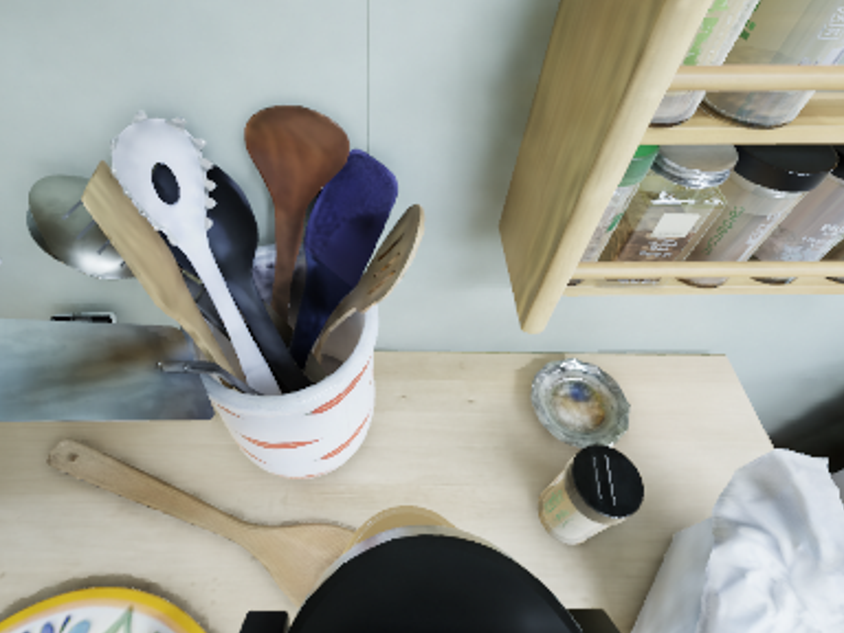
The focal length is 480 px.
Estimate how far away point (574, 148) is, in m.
0.235
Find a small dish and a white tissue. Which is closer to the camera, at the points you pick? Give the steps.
Small dish: at (594, 416), depth: about 47.7 cm
White tissue: at (772, 583), depth: about 27.9 cm
Depths: 27.9 < 47.7
Closer: white tissue
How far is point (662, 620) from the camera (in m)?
0.337
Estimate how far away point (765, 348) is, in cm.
53.7
